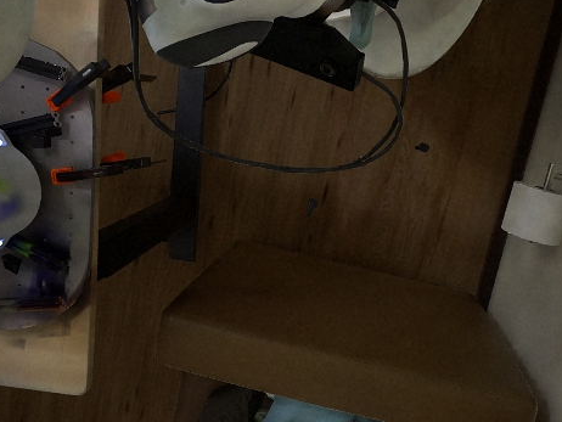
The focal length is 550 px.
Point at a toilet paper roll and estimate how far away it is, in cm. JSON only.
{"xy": [523, 214], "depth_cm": 110.7}
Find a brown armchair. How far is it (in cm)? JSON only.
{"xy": [292, 315], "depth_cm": 113.0}
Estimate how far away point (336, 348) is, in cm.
102.7
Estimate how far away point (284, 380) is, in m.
1.010
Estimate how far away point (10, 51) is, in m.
0.324
